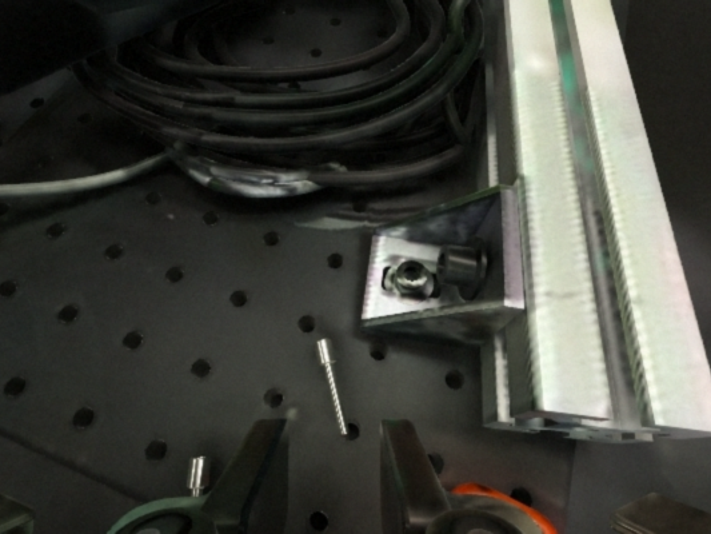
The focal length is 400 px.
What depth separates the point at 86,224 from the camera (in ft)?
0.488

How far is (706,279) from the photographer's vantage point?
15.7 centimetres

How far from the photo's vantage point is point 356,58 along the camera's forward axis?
0.487 ft

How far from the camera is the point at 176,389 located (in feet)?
0.405

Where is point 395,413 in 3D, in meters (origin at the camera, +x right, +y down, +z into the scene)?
(0.012, 0.044, 0.122)

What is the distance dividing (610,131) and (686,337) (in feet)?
0.206

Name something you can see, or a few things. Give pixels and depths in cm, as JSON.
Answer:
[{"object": "loose screw", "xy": [327, 361], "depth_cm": 12.3}]

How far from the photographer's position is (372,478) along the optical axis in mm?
114

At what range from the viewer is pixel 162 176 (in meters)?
0.159

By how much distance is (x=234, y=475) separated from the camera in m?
0.061

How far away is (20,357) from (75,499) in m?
0.048

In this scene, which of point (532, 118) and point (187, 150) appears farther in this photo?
point (187, 150)

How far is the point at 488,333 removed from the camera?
11.4cm

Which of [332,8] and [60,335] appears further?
[332,8]

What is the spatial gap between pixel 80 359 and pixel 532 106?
0.163 metres

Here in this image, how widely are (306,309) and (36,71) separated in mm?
123

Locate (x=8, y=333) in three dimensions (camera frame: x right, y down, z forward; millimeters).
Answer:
(-114, 22, 130)
